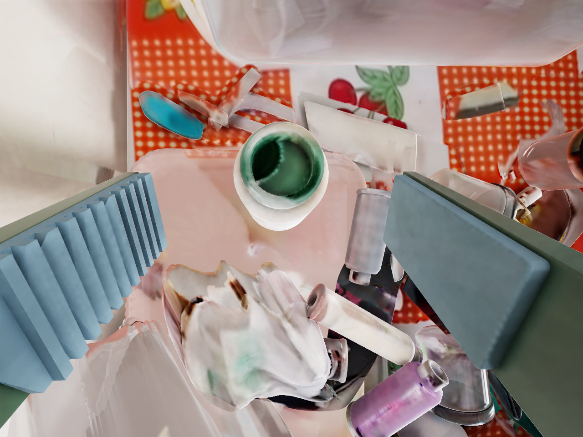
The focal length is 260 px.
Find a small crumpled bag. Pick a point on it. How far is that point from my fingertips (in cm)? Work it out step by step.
Where the fingertips would meet: pixel (274, 210), depth: about 7.9 cm
Small crumpled bag: pixel (271, 336), depth: about 15.3 cm
Forward = object depth - fingertip depth = 15.3 - 7.9 = 7.4 cm
Right of the fingertips: about -0.7 cm
Down from the fingertips: about 7.3 cm
Total distance = sqrt(forward^2 + right^2 + down^2) = sqrt(7.4^2 + (-0.7)^2 + 7.3^2) = 10.4 cm
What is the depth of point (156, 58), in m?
0.184
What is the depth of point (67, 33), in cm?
14.6
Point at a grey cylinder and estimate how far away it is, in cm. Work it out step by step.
Pixel: (361, 251)
Edges: (359, 284), (376, 189)
Apparent size = sqrt((376 - 359)^2 + (284 - 189)^2) = 97 px
Physical size: about 6.4 cm
Depth = focal length * physical size / apparent size = 260 * 6.4 / 97 = 17.2 cm
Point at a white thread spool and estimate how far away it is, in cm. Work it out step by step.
Pixel: (337, 318)
Edges: (356, 343), (373, 315)
Apparent size = sqrt((373 - 356)^2 + (343 - 315)^2) = 33 px
Physical size: about 2.1 cm
Depth = focal length * physical size / apparent size = 260 * 2.1 / 33 = 16.5 cm
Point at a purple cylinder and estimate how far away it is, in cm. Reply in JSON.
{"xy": [398, 400], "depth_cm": 15.0}
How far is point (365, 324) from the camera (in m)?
0.157
